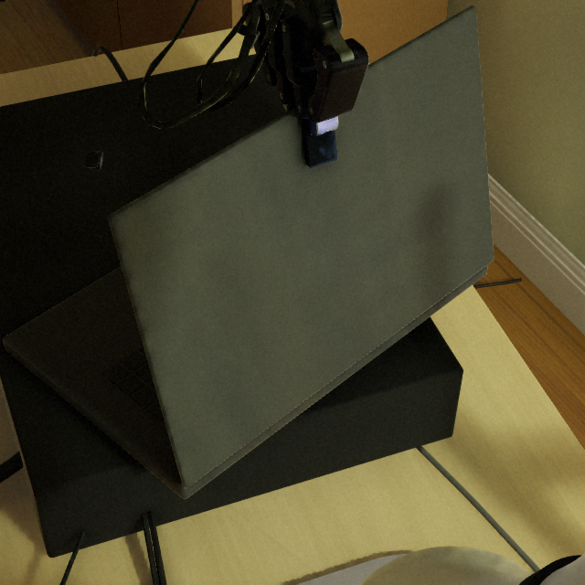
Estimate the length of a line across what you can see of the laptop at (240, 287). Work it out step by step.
Physical size ≈ 38.8 cm
Edges: (76, 410), (483, 105)
Size in the image = √((483 - 76)² + (410 - 105)²) = 509 px
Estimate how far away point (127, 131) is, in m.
1.23
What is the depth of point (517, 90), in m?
2.29
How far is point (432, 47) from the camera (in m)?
0.90
